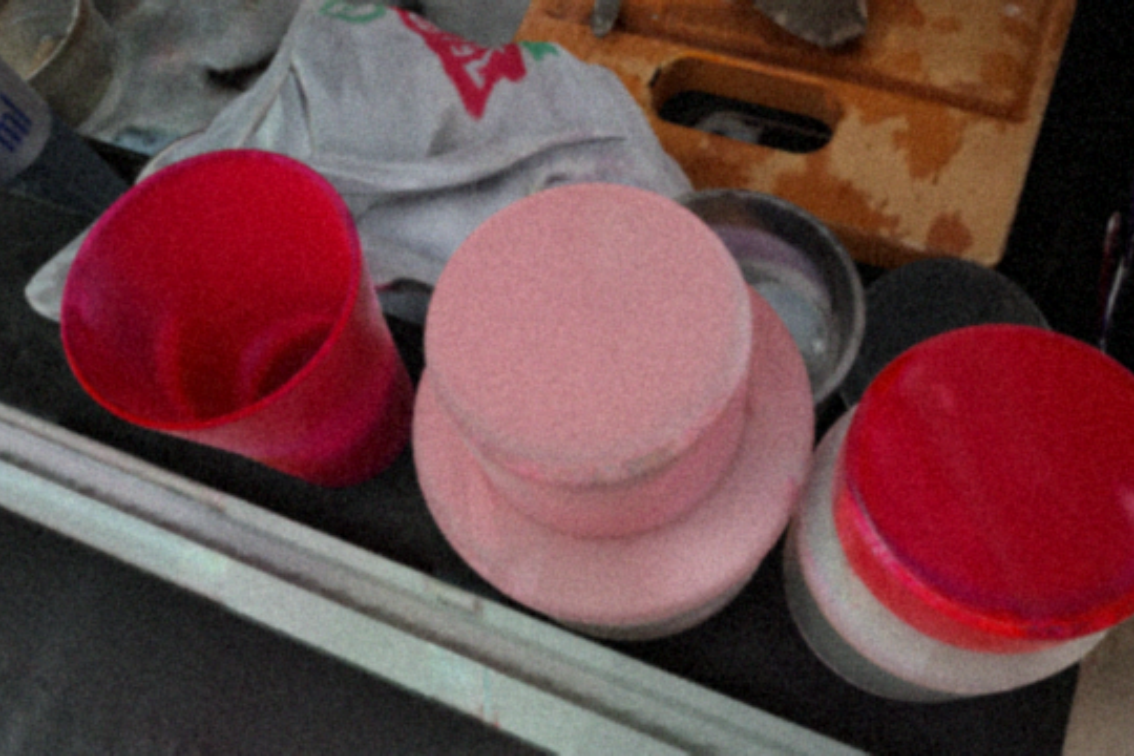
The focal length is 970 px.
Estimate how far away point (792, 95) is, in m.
0.542
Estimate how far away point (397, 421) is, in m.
0.283
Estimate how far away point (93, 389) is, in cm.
21.5
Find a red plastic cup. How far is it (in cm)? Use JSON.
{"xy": [223, 301], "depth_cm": 27.2}
